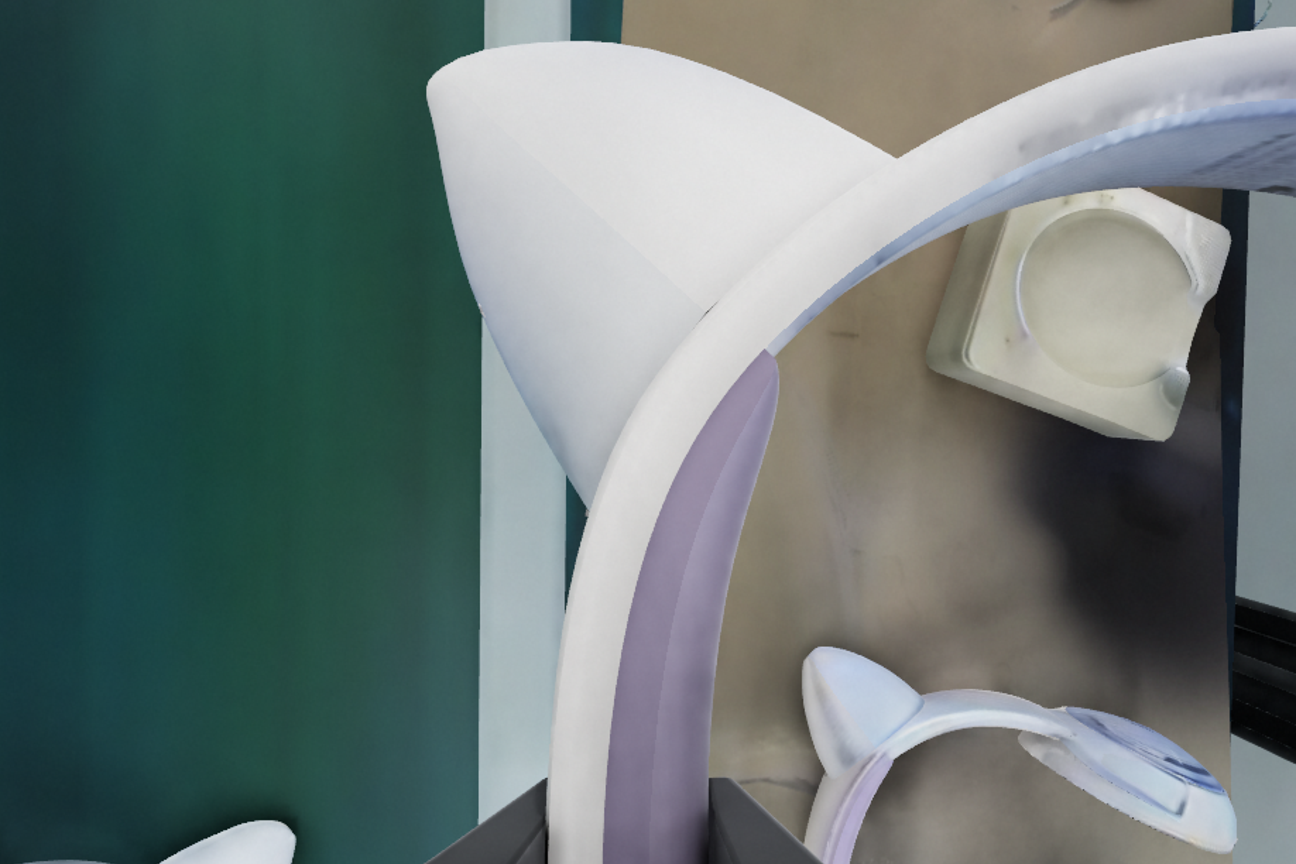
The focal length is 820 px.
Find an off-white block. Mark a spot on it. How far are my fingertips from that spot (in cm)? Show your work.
Where the fingertips would meet: at (639, 828), depth ≈ 9.5 cm
Off-white block: at (1121, 318), depth ≈ 39.5 cm
Forward = object depth − fingertip depth = 39.5 − 9.5 = 30.0 cm
Right of the fingertips ≈ 22.0 cm
Down from the fingertips ≈ -9.0 cm
Distance = √(forward² + right² + down²) = √(30.0² + 22.0² + (-9.0)²) = 38.3 cm
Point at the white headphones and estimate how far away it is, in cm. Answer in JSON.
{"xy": [640, 202], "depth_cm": 8.0}
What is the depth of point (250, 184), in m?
0.339
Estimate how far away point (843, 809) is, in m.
0.352
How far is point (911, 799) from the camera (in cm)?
39.6
